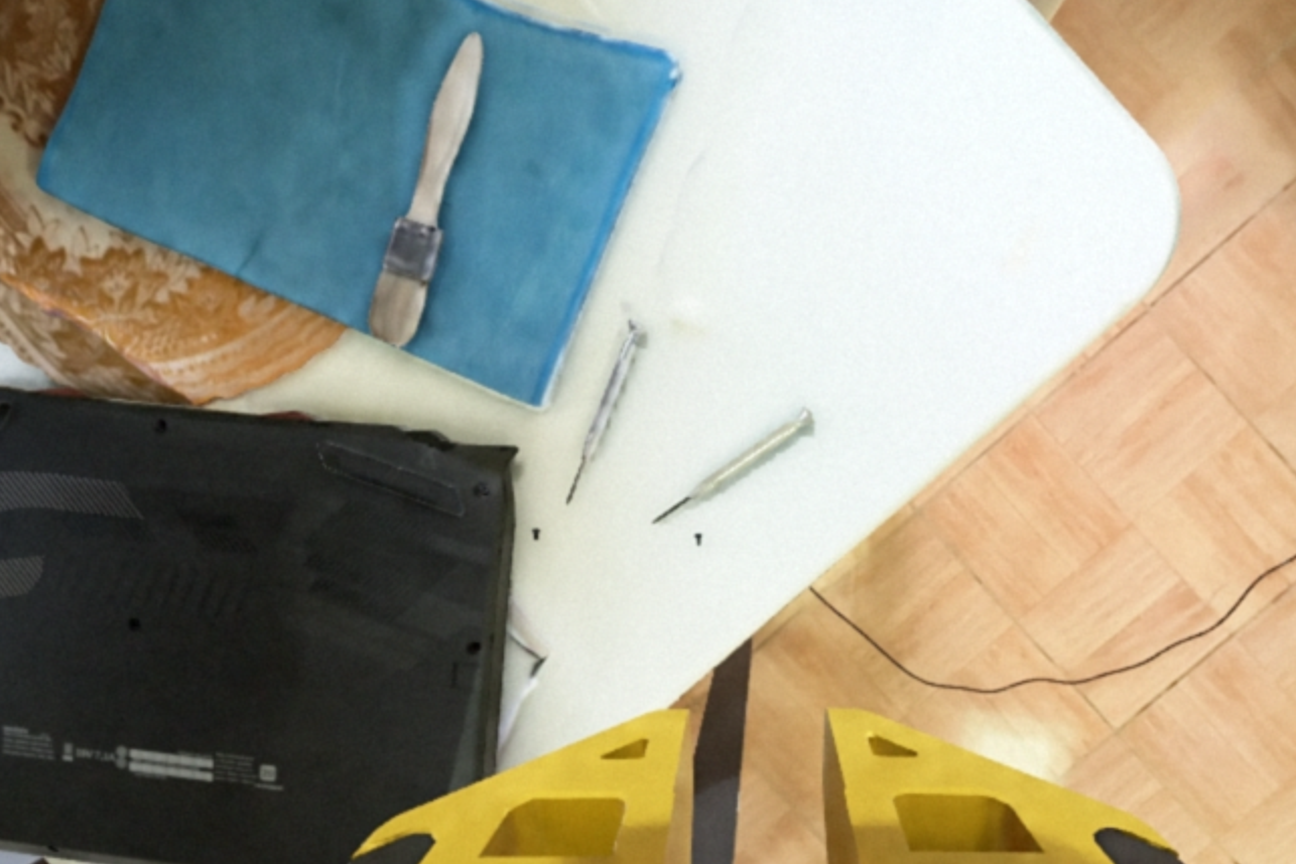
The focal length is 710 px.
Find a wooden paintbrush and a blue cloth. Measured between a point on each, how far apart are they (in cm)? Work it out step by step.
Wooden paintbrush: pixel (444, 127), depth ≈ 35.9 cm
Blue cloth: pixel (269, 63), depth ≈ 37.0 cm
Difference across the image ≈ 10.3 cm
Depth difference = 37.0 - 35.9 = 1.1 cm
Total distance = sqrt(difference across the image^2 + depth difference^2) = sqrt(10.3^2 + 1.1^2) = 10.4 cm
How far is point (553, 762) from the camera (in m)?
0.072
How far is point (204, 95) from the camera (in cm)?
37.1
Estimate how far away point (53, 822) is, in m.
0.378
